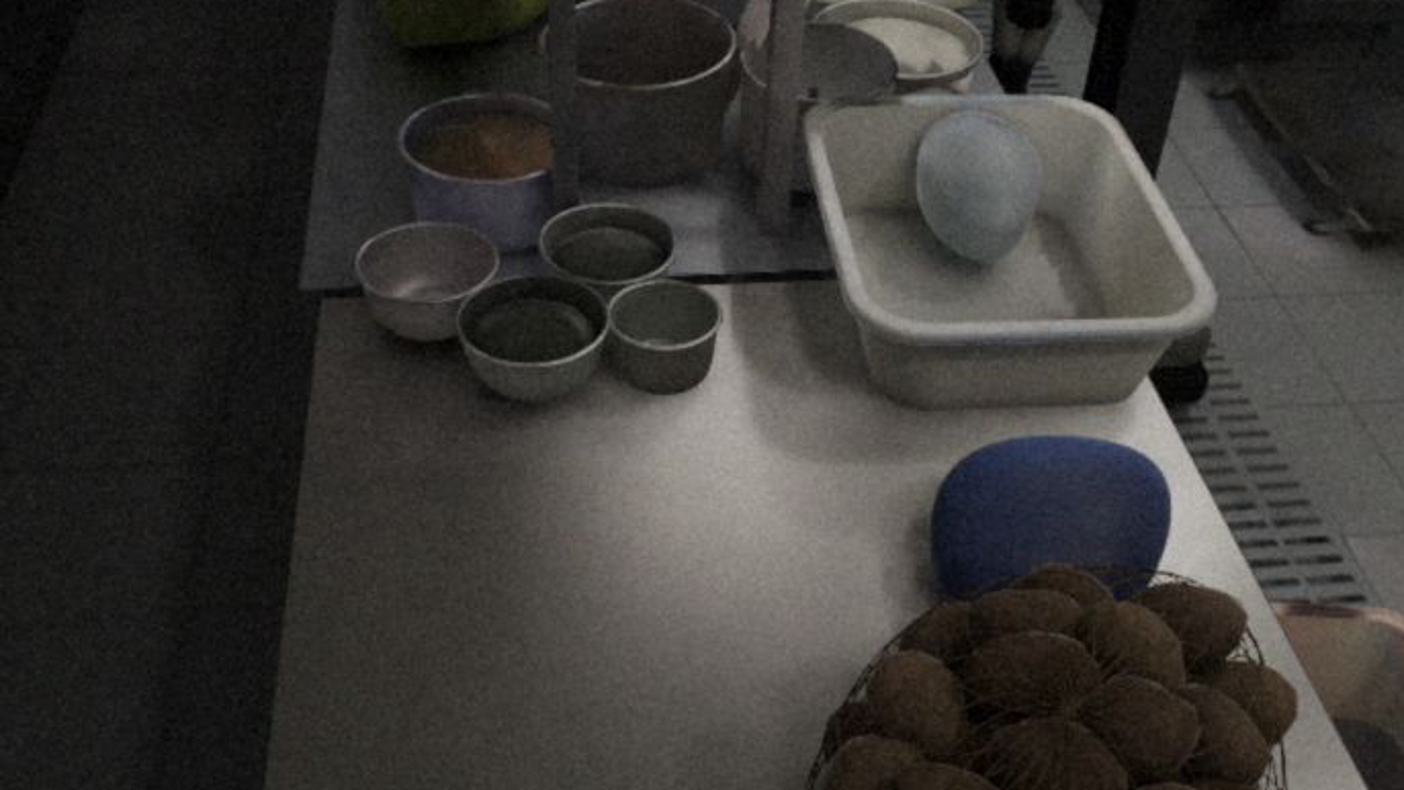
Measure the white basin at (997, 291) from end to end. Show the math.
Actual size ≈ 28.6 cm
Opposite edges: (831, 255), (1186, 238)
Apparent size = √((1186 − 831)² + (255 − 238)²) = 355 px
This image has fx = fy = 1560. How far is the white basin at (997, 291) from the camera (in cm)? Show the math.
Distance = focal length × actual size ÷ apparent size = 1560 × 28.6 ÷ 355 = 125.7 cm
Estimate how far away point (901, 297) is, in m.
1.310
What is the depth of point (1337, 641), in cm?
138.7
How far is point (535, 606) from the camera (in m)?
1.020
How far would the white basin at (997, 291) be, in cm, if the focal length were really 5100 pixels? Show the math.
Distance = focal length × actual size ÷ apparent size = 5100 × 28.6 ÷ 355 = 410.9 cm
